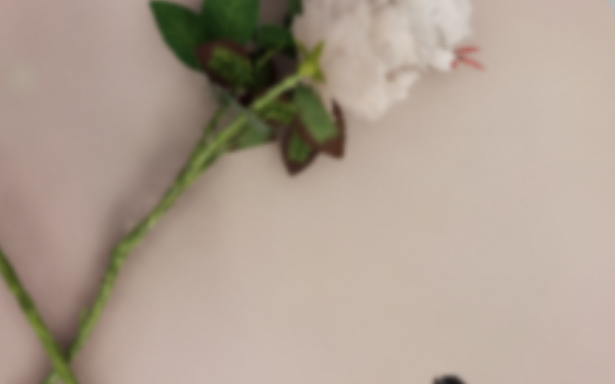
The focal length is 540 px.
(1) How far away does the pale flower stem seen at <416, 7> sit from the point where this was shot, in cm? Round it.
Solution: approximately 25 cm
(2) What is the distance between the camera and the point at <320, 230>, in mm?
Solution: approximately 282 mm
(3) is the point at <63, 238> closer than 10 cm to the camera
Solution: no
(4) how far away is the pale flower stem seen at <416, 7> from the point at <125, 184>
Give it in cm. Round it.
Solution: approximately 16 cm
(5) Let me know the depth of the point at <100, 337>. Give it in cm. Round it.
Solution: approximately 25 cm
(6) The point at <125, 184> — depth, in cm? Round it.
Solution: approximately 26 cm
